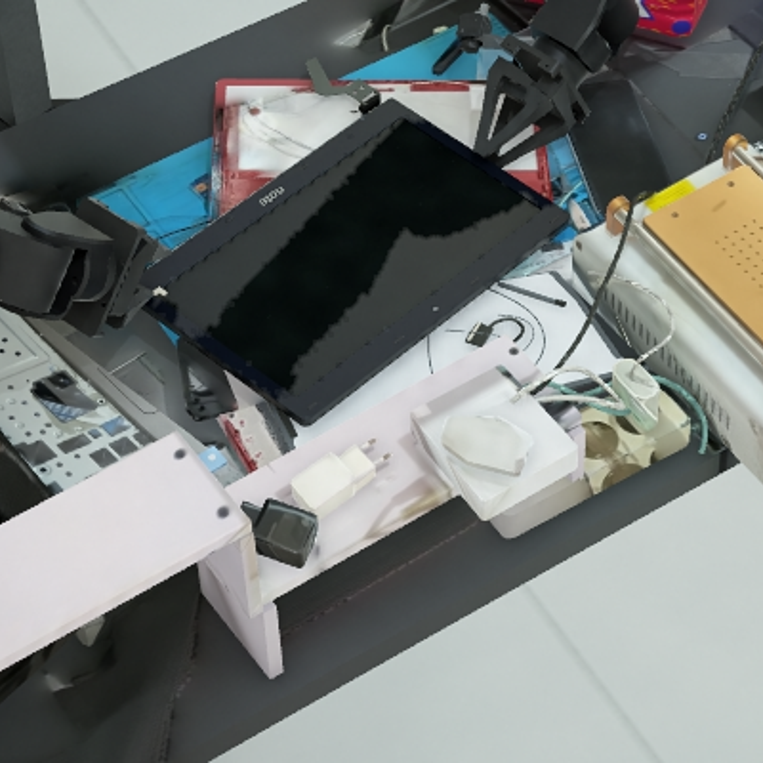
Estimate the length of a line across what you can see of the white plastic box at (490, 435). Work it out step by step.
Physical size ≈ 11.1 cm
Edge pixels: (453, 389), (536, 492)
Apparent size = sqrt((536 - 453)^2 + (492 - 389)^2) = 132 px
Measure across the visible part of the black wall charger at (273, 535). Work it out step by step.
Physical size ≈ 4.4 cm
Edge pixels: (266, 556), (285, 503)
Apparent size = sqrt((285 - 266)^2 + (556 - 503)^2) = 56 px
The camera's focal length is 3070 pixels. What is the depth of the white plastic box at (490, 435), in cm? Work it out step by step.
Depth = focal length * physical size / apparent size = 3070 * 11.1 / 132 = 258.2 cm
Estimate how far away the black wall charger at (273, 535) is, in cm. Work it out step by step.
Depth = focal length * physical size / apparent size = 3070 * 4.4 / 56 = 241.2 cm
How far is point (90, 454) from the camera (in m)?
2.542
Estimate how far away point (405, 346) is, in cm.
261.5
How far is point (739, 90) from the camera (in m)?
2.857
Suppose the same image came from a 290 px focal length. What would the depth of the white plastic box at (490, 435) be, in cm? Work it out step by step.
Depth = focal length * physical size / apparent size = 290 * 11.1 / 132 = 24.4 cm
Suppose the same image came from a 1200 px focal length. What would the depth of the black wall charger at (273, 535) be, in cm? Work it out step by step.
Depth = focal length * physical size / apparent size = 1200 * 4.4 / 56 = 94.3 cm
